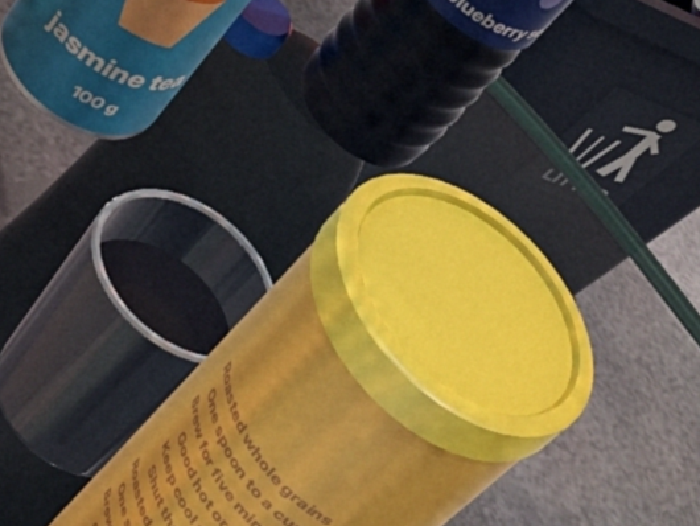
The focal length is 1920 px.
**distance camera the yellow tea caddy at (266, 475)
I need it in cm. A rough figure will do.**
That's 41 centimeters.

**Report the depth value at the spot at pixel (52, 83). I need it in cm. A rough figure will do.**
The depth is 67 centimeters.

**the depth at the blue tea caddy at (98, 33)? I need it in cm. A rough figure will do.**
Maybe 65 centimeters.

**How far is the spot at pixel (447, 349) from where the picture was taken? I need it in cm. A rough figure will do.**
I'd estimate 40 centimeters.

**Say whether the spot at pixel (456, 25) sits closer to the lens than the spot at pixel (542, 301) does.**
no

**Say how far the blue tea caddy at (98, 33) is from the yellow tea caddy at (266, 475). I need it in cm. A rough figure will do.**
The distance is about 27 centimeters.

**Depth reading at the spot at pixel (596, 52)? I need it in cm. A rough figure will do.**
Around 116 centimeters.

